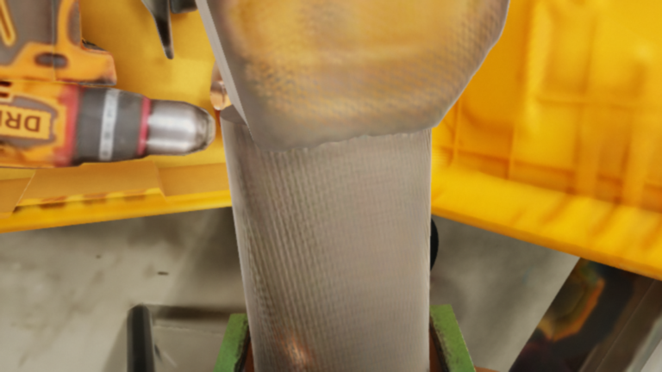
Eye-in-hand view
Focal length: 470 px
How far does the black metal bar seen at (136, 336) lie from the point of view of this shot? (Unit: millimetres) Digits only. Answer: 1102
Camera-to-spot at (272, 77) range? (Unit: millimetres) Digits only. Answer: 76
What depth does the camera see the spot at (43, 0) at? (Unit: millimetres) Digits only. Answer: 266
